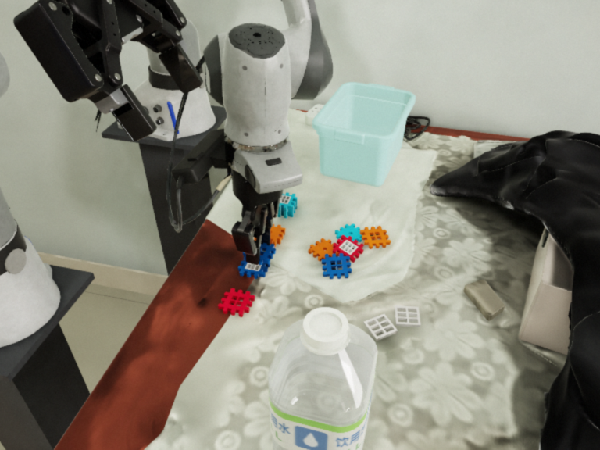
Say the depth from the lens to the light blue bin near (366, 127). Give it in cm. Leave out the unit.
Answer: 119.5
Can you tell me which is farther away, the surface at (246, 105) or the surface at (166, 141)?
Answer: surface at (166, 141)
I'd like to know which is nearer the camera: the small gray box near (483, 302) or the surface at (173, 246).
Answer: small gray box near (483, 302)
